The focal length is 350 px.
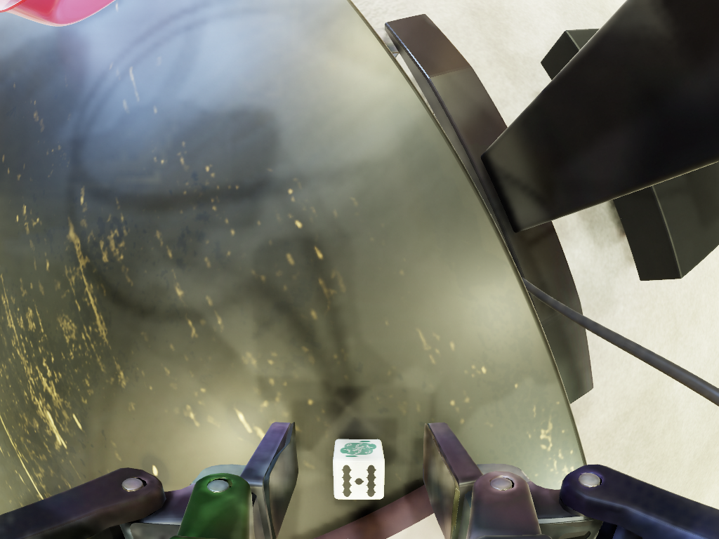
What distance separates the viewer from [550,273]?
37.3 cm

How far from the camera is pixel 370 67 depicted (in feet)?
0.382

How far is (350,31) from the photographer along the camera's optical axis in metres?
0.117

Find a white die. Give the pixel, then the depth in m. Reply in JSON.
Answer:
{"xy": [361, 458], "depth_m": 0.095}

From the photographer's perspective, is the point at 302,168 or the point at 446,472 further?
the point at 302,168

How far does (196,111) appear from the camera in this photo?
0.374ft

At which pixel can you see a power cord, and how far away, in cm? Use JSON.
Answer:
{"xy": [678, 376], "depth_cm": 11.2}

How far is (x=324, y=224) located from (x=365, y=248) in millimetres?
16

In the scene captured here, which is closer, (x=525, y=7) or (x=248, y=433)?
(x=248, y=433)

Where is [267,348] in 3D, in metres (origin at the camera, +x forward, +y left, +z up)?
(0.111, 0.031, -0.026)

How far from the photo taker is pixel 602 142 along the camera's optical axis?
0.187 meters

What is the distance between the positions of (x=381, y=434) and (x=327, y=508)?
0.126 ft

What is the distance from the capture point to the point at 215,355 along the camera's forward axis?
0.362 feet

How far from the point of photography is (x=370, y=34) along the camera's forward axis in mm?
117

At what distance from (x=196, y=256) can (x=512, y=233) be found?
0.356 metres

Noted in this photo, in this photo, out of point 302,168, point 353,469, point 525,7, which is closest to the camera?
point 353,469

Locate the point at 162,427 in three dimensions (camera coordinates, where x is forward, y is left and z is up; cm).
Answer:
(10.8, 7.6, -6.1)

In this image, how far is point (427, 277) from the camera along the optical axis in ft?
0.371

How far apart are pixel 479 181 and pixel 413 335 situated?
32.6 cm
